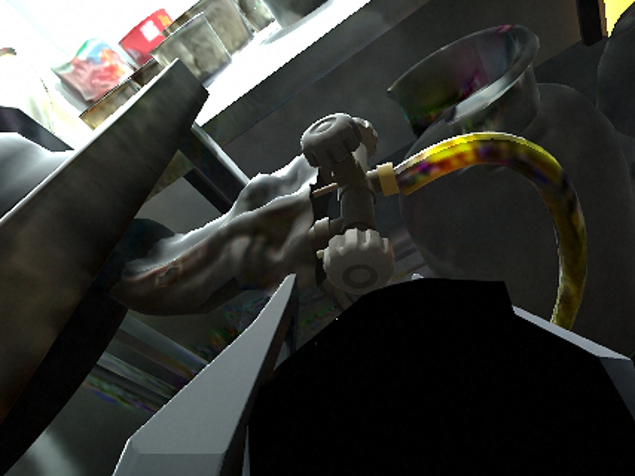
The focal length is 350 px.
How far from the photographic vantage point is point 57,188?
19.3 cm

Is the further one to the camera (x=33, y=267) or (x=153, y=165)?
(x=153, y=165)

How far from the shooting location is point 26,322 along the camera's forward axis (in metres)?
0.154

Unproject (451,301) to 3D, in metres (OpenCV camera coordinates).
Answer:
(0.007, 0.003, 0.018)

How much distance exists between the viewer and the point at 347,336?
0.020 meters

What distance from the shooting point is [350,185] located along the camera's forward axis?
17.1 cm

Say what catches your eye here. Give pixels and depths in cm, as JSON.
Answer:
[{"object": "gas hose", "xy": [481, 148], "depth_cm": 16.2}, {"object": "gas valve knob", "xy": [366, 259], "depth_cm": 13.1}]

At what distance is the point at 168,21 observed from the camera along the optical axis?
3.236 ft

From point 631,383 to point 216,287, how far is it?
0.180 metres

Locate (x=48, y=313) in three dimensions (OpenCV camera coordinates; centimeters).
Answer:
(-11.6, 3.3, 16.3)

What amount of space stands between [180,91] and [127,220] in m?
0.180

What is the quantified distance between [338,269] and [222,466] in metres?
0.082

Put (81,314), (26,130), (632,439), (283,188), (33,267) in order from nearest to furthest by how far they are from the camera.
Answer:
(632,439) → (33,267) → (283,188) → (81,314) → (26,130)

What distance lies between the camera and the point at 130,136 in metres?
0.258

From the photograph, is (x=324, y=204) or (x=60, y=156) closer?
(x=324, y=204)

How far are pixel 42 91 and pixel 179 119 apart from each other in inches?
19.64

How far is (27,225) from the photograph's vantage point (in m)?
0.172

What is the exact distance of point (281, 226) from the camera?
0.185 metres
